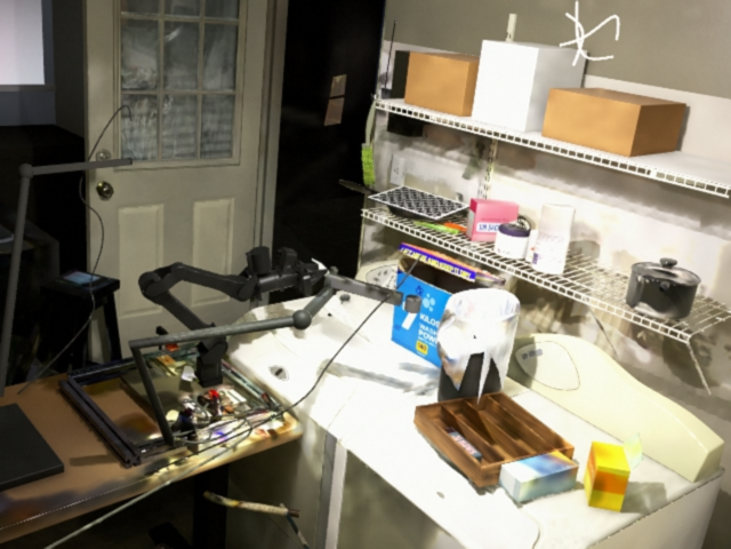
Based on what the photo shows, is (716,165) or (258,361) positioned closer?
(716,165)

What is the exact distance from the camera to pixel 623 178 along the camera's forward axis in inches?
94.11

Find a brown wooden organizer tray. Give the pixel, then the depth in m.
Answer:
[497, 424], 2.027 m

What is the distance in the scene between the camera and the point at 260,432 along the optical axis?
2.135m

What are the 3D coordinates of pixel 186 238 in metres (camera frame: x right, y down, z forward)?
(-0.835, -0.168, 3.661)

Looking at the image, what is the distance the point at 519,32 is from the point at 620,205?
2.181 ft

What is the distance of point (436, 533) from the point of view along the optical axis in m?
1.788

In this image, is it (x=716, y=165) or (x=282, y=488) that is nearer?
(x=716, y=165)

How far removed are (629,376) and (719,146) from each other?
2.246 feet

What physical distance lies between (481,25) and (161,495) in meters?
2.159

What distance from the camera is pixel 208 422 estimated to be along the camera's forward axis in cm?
205.4

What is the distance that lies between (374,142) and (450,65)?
0.756 meters

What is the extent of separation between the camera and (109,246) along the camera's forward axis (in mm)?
3436

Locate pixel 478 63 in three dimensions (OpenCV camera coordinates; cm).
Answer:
(34.6, -64.9, 241.3)

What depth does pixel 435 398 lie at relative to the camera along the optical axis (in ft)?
7.020

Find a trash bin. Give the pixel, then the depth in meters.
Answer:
(476, 350), 2.006 meters

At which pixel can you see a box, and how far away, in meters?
(608, 125), 2.084 meters

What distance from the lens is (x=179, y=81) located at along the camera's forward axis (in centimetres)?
341.2

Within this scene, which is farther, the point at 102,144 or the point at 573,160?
the point at 102,144

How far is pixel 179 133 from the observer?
349.1 cm
